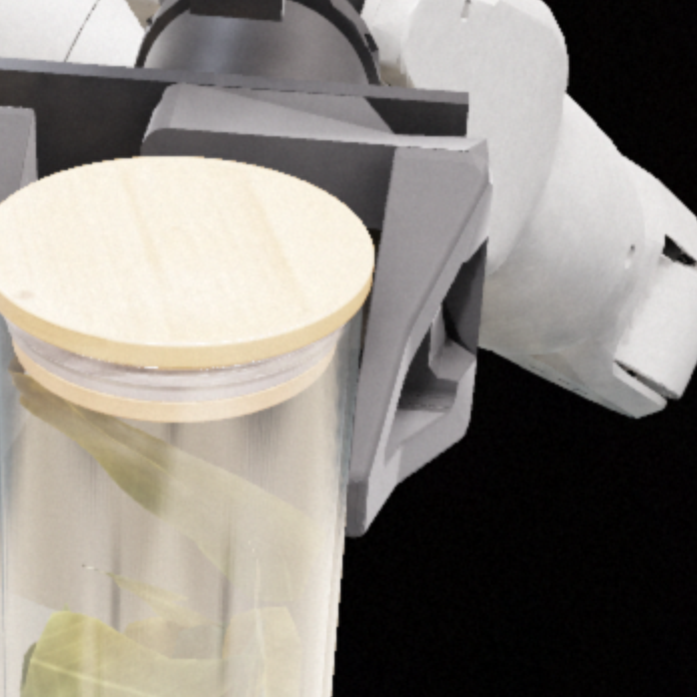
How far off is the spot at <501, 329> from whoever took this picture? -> approximately 722 mm
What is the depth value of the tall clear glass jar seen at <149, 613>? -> approximately 324 mm
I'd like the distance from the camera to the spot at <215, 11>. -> approximately 397 mm
